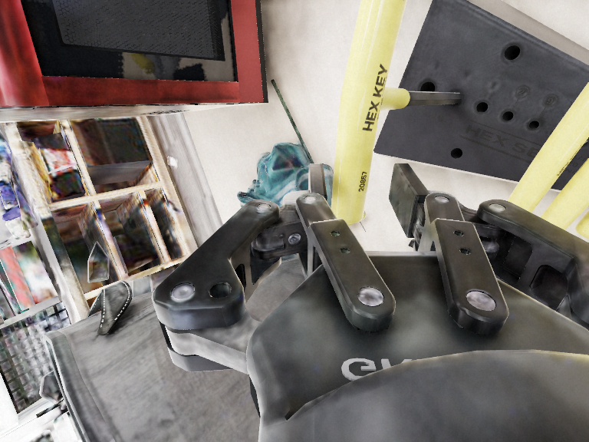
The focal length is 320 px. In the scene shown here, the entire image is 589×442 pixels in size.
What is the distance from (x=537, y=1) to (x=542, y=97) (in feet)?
0.245

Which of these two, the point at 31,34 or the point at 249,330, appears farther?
the point at 31,34

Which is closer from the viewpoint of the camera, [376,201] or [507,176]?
[507,176]

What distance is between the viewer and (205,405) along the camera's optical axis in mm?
232

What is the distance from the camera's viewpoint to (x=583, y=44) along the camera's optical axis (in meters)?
0.220

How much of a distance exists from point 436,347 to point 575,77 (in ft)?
0.781

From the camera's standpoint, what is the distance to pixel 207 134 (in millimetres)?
561

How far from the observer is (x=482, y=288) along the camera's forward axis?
0.076 m

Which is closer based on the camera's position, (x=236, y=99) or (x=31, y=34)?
(x=31, y=34)

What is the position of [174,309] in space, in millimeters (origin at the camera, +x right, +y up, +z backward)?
(-30, -22, -77)

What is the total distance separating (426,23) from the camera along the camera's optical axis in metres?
0.240

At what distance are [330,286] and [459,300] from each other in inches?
1.22

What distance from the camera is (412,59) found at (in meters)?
0.253

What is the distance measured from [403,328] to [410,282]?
17mm

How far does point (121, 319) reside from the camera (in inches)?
12.95

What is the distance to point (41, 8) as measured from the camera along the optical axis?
0.233 metres

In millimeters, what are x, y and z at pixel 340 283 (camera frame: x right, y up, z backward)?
(11, -15, -78)

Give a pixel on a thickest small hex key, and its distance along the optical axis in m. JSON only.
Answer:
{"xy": [523, 196], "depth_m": 0.164}
